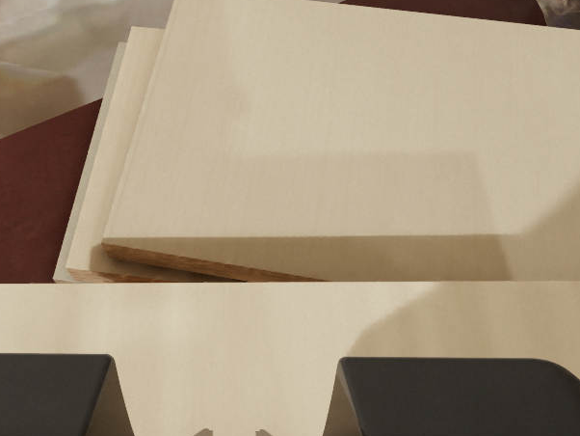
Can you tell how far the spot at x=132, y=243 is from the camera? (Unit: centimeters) 29.4
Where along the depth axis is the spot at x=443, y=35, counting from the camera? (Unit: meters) 0.370
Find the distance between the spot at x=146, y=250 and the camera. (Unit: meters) 0.293
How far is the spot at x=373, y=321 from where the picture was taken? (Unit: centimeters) 22.5
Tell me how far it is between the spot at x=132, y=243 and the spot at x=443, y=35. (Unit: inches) 8.8
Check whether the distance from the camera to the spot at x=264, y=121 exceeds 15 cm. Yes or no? yes
